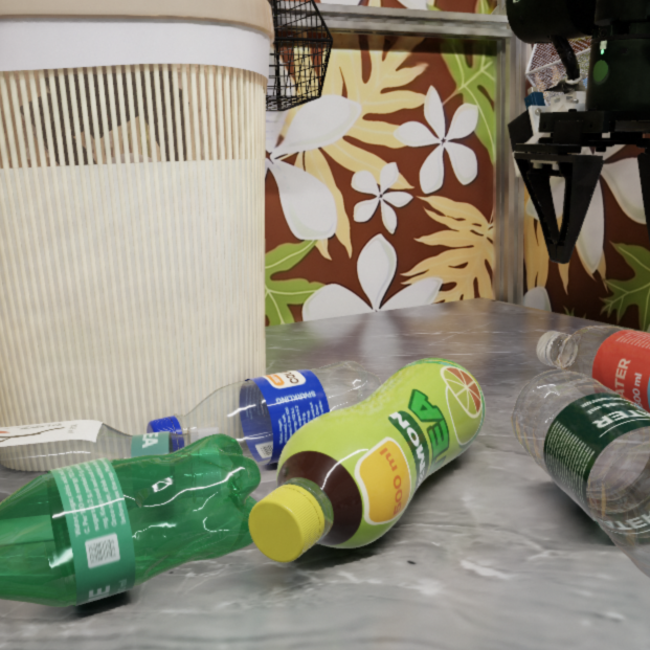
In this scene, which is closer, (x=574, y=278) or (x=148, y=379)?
(x=148, y=379)

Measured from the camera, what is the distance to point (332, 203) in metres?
0.979

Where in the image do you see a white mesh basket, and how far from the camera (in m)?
(553, 64), 0.785 m

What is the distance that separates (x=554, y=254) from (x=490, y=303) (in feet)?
1.692

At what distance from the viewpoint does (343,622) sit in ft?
1.010

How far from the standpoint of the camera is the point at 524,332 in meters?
0.827

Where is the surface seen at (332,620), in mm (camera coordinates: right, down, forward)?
(3, 126, 310)

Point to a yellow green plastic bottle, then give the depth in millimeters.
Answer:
[326, 460], 341 millimeters

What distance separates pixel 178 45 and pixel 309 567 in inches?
11.97

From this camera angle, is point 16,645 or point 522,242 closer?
point 16,645

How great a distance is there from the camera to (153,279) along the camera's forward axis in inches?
18.14

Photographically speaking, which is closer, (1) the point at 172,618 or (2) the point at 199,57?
(1) the point at 172,618

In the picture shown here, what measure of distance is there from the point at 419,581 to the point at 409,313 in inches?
25.52

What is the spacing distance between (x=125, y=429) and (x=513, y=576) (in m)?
0.268

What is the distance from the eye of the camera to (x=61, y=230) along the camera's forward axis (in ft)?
1.441

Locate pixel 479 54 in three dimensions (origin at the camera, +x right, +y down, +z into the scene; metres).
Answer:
(0.221, -0.385, 1.042)

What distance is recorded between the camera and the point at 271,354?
0.779m

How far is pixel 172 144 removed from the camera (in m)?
0.444

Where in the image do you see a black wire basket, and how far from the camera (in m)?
(288,98), 0.792 m

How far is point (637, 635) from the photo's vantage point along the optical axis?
11.44 inches
